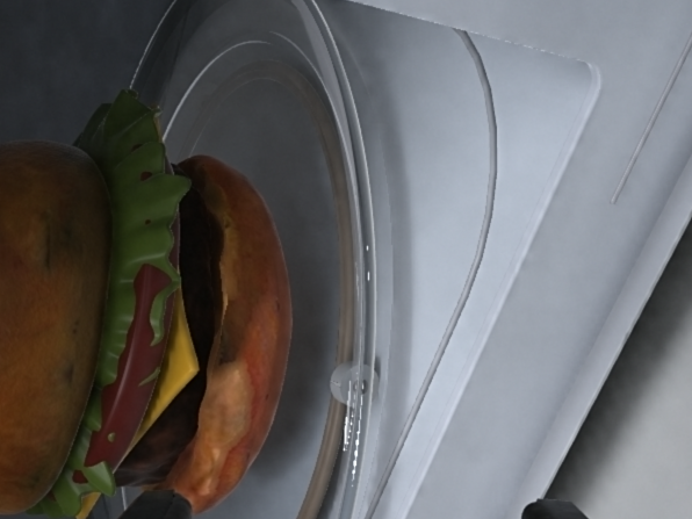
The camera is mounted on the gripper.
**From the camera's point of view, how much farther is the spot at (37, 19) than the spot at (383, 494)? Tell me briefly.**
Something like 15.9 cm.

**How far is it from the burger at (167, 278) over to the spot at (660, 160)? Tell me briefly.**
Straight line: 11.5 cm.

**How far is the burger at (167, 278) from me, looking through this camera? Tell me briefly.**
Roughly 23.8 cm.

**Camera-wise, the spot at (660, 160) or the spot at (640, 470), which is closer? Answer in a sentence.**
The spot at (660, 160) sits closer.

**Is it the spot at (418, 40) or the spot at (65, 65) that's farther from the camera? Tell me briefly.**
The spot at (65, 65), I'd say.

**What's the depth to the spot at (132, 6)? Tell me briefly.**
Roughly 39.5 cm from the viewpoint.

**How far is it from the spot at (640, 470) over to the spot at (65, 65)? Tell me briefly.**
About 27.8 cm, straight-line.

